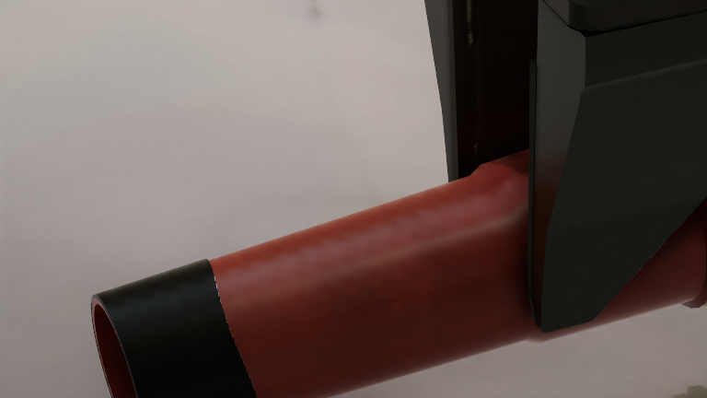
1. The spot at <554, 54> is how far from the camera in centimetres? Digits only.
51.4
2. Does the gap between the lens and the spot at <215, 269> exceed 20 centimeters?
yep
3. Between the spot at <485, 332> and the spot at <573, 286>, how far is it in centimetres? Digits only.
2.1
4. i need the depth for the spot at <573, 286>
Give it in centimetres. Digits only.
55.1
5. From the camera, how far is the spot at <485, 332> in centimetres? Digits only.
55.8
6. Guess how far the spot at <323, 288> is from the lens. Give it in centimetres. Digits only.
54.6
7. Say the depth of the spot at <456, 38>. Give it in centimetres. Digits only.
56.7
